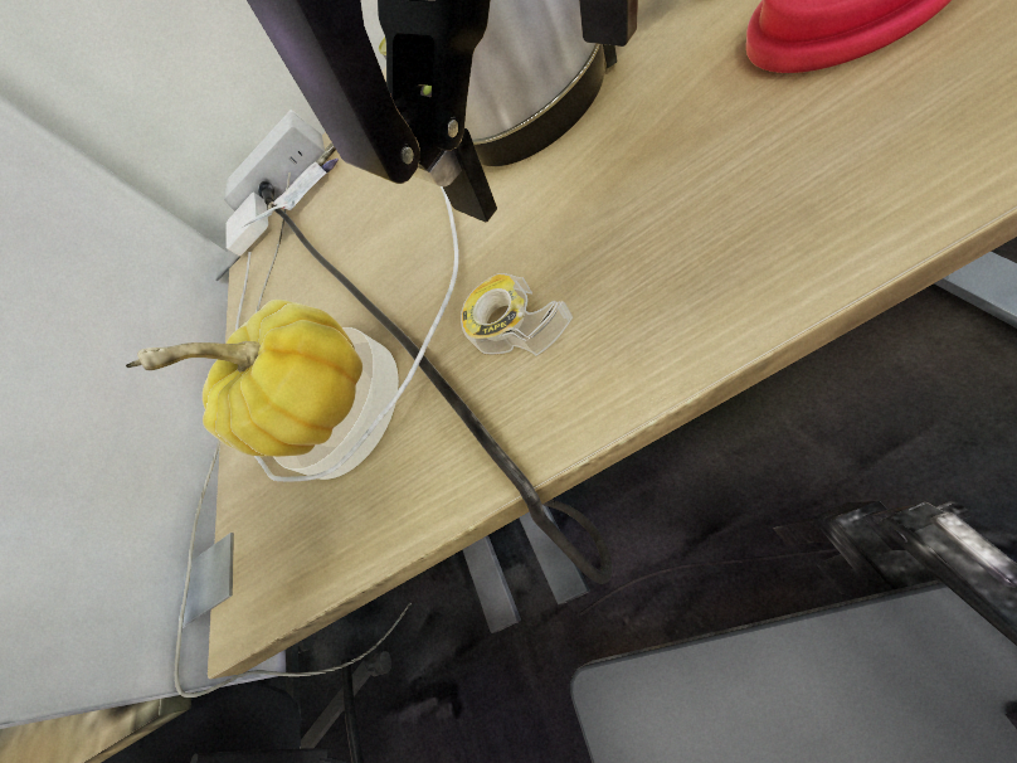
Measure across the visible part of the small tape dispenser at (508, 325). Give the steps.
Real size: about 5.6 cm
Endpoints: (492, 353), (530, 289)
Size in pixels = sqrt((530 - 492)^2 + (353 - 289)^2) = 74 px
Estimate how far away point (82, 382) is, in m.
0.40
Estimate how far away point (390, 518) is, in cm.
27.0
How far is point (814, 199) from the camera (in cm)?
20.0
